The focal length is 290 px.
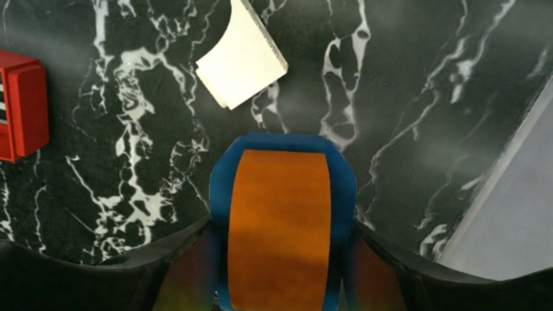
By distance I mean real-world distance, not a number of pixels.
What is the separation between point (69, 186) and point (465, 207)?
31.6 centimetres

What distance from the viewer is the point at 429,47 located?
0.174m

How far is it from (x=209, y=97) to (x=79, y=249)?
0.655ft

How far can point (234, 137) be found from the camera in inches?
8.20

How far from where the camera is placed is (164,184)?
0.753 ft

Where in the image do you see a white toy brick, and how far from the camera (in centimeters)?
[231,60], 15.4 centimeters

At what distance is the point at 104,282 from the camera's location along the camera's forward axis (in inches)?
2.08

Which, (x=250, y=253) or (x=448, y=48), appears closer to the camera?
(x=250, y=253)

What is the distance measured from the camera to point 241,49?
152 millimetres

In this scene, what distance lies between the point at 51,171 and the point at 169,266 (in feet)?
0.723

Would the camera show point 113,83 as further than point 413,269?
Yes

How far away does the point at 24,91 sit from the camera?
0.180m

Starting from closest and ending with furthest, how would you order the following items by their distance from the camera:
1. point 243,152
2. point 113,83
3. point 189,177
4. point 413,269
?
point 413,269 → point 243,152 → point 113,83 → point 189,177

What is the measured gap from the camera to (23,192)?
24.3 cm

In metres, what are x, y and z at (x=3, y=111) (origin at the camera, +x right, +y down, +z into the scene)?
(-0.202, -0.033, 0.213)

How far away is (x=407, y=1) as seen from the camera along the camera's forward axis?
0.165 metres

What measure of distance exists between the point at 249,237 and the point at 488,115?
18.5 cm

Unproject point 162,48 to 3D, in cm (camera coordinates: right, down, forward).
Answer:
(-7.4, -6.9, 18.6)
